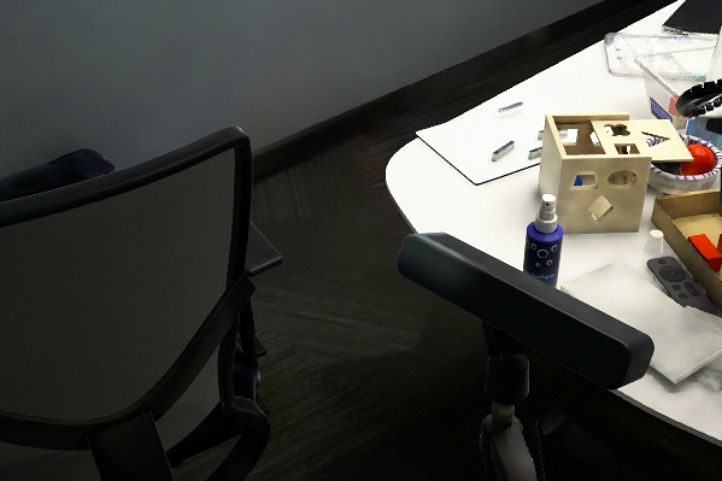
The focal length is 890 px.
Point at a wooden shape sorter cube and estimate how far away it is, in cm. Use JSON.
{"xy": [594, 207], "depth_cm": 146.2}
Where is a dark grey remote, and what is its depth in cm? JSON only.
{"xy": [673, 279], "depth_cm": 131.1}
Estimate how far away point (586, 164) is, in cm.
133.6
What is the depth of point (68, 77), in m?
2.306
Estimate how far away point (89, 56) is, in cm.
232.5
